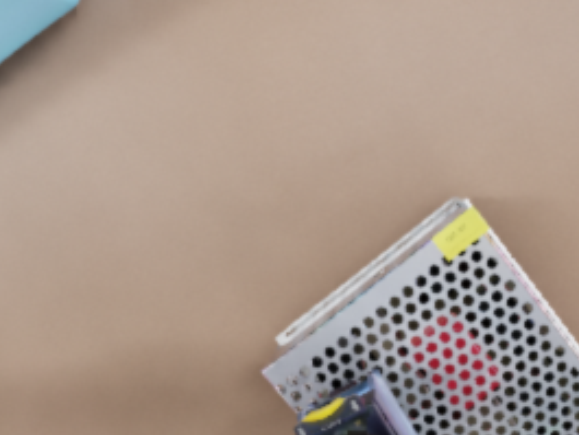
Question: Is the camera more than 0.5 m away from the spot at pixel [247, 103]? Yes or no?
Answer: no

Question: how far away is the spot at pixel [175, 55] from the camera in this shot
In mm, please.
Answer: 257

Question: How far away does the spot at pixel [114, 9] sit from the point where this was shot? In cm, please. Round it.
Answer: 26

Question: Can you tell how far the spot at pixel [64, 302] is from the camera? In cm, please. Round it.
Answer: 27

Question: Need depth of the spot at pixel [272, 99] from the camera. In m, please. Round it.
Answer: 0.25

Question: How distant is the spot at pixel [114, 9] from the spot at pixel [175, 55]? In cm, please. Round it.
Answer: 4

